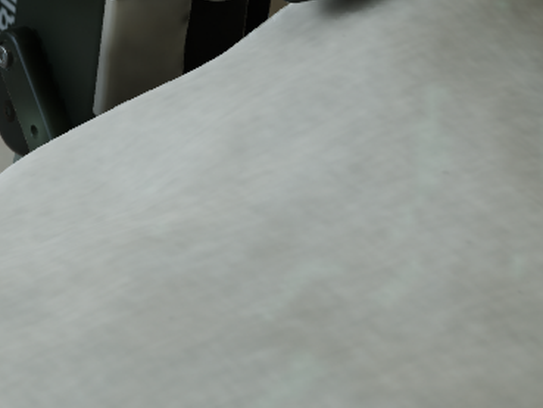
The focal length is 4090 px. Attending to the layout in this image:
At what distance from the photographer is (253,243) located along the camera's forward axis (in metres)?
0.746

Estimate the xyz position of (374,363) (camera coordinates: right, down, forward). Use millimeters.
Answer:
(18, 28, 718)

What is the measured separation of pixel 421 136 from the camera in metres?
0.776

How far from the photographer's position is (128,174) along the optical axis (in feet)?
2.577

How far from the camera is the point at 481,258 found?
0.744m

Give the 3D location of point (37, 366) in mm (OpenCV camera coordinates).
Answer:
(-41, 28, 716)

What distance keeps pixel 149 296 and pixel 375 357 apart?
4.3cm

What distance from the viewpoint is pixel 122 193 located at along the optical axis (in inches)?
30.66

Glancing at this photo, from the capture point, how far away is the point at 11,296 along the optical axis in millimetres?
738

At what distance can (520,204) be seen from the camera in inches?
29.87

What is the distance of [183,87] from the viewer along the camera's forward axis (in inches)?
31.95

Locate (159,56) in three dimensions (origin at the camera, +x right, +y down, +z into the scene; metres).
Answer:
(-0.024, -0.032, 0.883)

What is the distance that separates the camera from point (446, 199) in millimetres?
758
